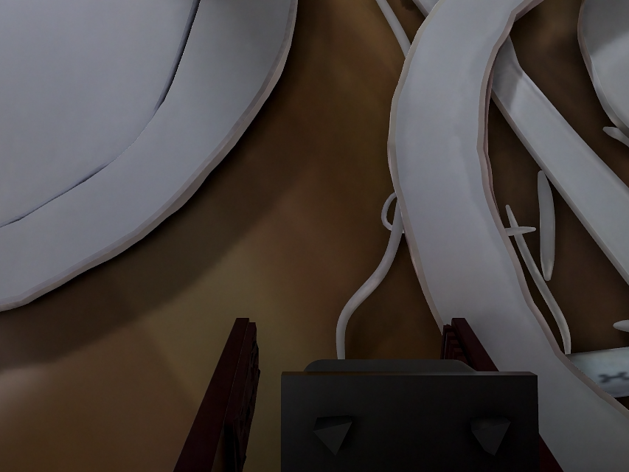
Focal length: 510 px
Q1. distance the surface at column 593, row 279 and the white disc at column 21, row 271
1. 52.7 centimeters 2. 22.3 centimeters 3. 34.3 centimeters
A1. 2

Q2. Could you estimate how far the white disc at column 21, row 271 is from the camera?
1. 32.8 centimeters 2. 55.2 centimeters 3. 19.5 centimeters 4. 11.6 centimeters
A2. 3

Q3. Which has the larger depth value, the surface at column 581, row 128 or the surface at column 625, row 188?
1. the surface at column 581, row 128 2. the surface at column 625, row 188
A3. 1

Q4. How far is the thin pale shaving at column 548, row 267 from me, looking through this camera?
1. 19.6 centimeters 2. 7.9 centimeters 3. 30.9 centimeters 4. 12.4 centimeters
A4. 1

